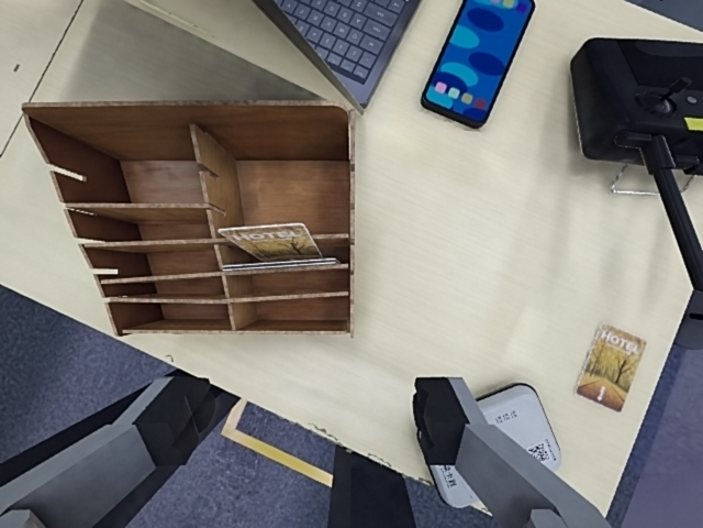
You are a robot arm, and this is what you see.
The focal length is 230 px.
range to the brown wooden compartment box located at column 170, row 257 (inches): 8.8
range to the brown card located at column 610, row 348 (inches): 10.1
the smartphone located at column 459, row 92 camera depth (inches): 10.4
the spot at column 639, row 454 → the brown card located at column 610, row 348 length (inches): 52.4
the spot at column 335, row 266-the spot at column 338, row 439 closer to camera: spot at column 335, row 266
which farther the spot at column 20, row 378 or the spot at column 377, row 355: spot at column 20, row 378
